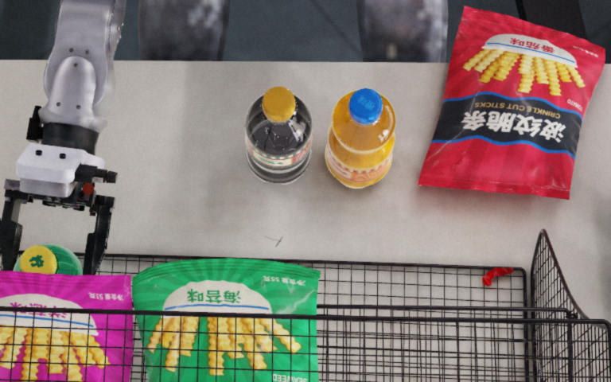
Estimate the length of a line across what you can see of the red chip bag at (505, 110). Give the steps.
True size ~ 13.5 cm
Endpoints: (444, 95), (580, 130)
Size in pixels = sqrt((580 - 444)**2 + (130 - 95)**2) = 140 px
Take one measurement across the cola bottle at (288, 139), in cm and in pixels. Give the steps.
True size ~ 6.1 cm
Endpoints: (245, 139), (312, 139)
Size in pixels = 312 - 245 = 67 px
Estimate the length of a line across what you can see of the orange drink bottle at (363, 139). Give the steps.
True size ~ 6.1 cm
Endpoints: (327, 134), (393, 144)
Size in pixels = sqrt((393 - 327)**2 + (144 - 134)**2) = 67 px
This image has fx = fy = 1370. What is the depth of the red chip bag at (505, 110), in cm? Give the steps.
Depth = focal length * true size / size in pixels = 1370 * 13.5 / 140 = 132.1 cm
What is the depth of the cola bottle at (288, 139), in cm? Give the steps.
Depth = focal length * true size / size in pixels = 1370 * 6.1 / 67 = 124.7 cm
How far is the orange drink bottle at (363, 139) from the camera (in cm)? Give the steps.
Depth = focal length * true size / size in pixels = 1370 * 6.1 / 67 = 124.7 cm
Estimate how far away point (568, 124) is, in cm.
130.8
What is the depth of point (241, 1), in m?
2.230
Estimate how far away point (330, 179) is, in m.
1.328
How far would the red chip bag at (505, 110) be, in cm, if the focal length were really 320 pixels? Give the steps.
Depth = focal length * true size / size in pixels = 320 * 13.5 / 140 = 30.9 cm
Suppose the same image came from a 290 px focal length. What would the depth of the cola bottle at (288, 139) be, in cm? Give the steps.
Depth = focal length * true size / size in pixels = 290 * 6.1 / 67 = 26.4 cm
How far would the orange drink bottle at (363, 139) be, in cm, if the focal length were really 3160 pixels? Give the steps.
Depth = focal length * true size / size in pixels = 3160 * 6.1 / 67 = 287.7 cm
